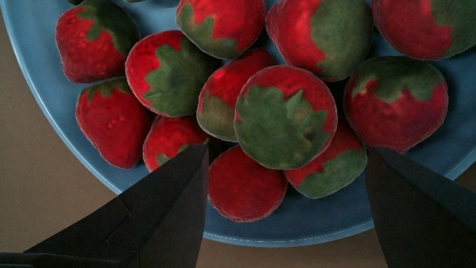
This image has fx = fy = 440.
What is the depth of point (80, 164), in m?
0.234
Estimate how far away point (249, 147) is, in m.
0.134
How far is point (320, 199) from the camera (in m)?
0.171
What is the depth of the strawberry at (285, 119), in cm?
13.1
